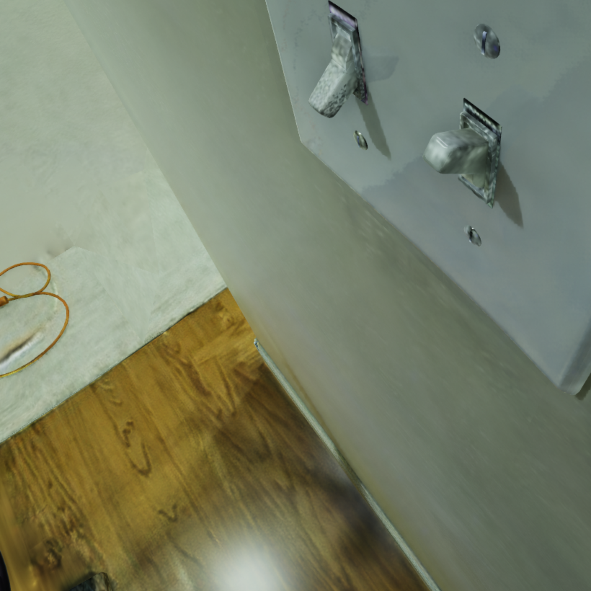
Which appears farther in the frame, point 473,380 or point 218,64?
point 218,64

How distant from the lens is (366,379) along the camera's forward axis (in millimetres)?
442

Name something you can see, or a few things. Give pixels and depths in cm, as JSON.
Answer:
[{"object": "light switch toggle", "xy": [457, 157], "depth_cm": 12.0}]

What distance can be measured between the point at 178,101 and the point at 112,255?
1522mm

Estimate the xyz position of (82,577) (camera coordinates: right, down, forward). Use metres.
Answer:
(-0.496, 0.655, 1.425)

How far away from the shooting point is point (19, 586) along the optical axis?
144.2 centimetres

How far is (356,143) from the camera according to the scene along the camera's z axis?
18.4 cm

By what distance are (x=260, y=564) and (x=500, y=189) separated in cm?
138.8

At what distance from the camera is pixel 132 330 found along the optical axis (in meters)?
1.718

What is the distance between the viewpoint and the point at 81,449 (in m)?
1.581

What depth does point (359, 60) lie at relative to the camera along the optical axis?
0.491 ft

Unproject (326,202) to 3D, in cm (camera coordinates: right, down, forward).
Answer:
(1.3, -3.9, 25.8)

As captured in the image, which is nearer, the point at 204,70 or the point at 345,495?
the point at 204,70

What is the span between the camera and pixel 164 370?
164.7cm

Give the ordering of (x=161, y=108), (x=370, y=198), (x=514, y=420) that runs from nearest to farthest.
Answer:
(x=370, y=198) → (x=514, y=420) → (x=161, y=108)

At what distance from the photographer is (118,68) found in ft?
1.986

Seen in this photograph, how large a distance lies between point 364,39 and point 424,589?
1.348 metres

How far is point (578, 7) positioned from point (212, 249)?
0.898 metres
